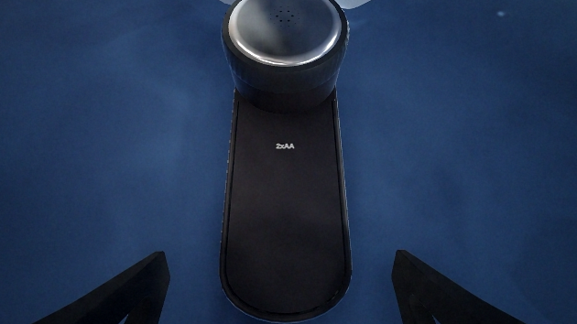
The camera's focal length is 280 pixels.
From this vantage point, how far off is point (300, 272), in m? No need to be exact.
Around 0.11 metres

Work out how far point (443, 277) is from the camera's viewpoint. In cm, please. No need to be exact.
Around 8 centimetres

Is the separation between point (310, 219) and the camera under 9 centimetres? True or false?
False

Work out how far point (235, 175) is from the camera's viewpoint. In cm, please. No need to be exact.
Around 13 centimetres

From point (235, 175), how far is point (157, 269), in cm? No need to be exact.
Around 5 centimetres

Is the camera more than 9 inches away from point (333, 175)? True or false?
False

